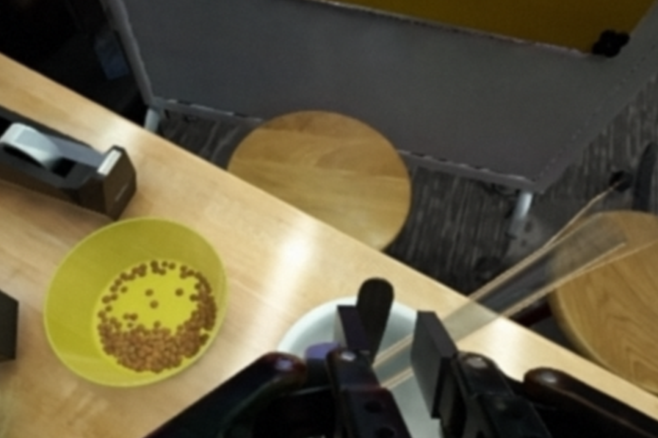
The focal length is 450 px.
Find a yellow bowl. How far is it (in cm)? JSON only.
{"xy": [80, 352], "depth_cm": 30.4}
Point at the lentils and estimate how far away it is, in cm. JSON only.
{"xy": [174, 360], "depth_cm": 32.2}
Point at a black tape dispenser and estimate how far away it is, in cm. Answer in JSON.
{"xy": [18, 163], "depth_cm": 33.4}
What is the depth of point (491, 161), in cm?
123.2
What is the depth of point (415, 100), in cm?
110.9
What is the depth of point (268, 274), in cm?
36.1
